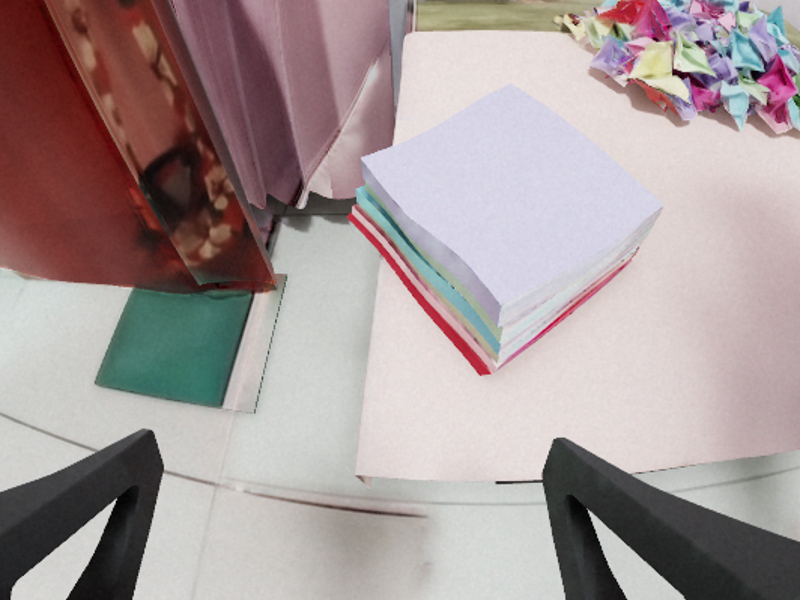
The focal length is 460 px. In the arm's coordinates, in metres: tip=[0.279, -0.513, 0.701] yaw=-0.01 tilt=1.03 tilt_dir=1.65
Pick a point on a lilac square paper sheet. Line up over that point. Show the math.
Lilac square paper sheet: at (569, 193)
Spot straight below the gripper: (417, 551)
Error right in the picture ≈ 0.111 m
Error up in the picture ≈ 0.158 m
Picture right, in the arm's axes = (cos(yaw), sin(yaw)) = (cos(-0.01), sin(-0.01)) = (1.000, -0.010)
Picture up, in the arm's axes = (-sin(yaw), cos(yaw)) = (0.010, 1.000)
Move = error right × picture right + error up × picture up = 0.111 × (1.000, -0.010) + 0.158 × (0.010, 1.000) = (0.113, 0.157) m
New position = tip + move = (0.279, -0.513) + (0.113, 0.157) = (0.392, -0.356) m
Distance to move = √(0.113² + 0.157²) = 0.193 m
Lined up to begin with (within 0.02 m)? 0.193 ≥ 0.02, so no
